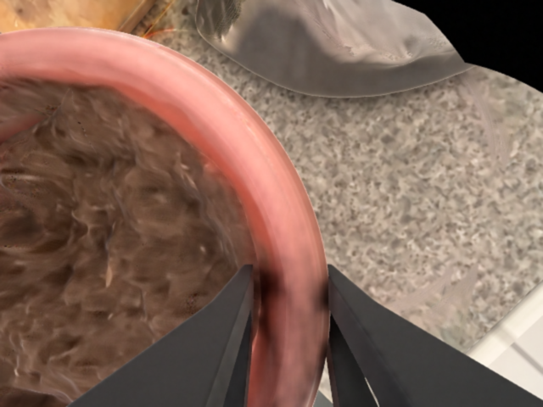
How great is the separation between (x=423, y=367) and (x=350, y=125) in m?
0.225

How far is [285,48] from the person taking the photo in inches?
9.14

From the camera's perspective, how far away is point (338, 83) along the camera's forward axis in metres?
0.241

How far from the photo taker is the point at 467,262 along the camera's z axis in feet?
0.838

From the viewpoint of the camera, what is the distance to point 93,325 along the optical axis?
0.140 m

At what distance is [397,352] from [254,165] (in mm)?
58

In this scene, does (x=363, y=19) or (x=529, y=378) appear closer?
(x=363, y=19)

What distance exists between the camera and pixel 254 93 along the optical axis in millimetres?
280

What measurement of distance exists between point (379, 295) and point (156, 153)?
19.6 centimetres

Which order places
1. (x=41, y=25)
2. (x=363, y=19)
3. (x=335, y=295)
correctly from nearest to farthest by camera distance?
(x=335, y=295) → (x=363, y=19) → (x=41, y=25)

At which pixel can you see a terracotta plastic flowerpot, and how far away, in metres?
(186,88), 0.105 metres

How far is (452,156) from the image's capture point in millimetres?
257

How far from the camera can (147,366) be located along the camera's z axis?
0.061 meters

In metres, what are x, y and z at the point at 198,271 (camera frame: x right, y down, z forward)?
(-0.027, 0.025, 0.141)

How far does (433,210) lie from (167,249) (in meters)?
0.190

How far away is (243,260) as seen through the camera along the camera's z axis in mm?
127

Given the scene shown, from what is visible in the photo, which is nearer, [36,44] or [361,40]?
[36,44]

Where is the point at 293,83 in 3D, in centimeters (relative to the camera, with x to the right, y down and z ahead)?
(1.4, -7.9, 25.2)
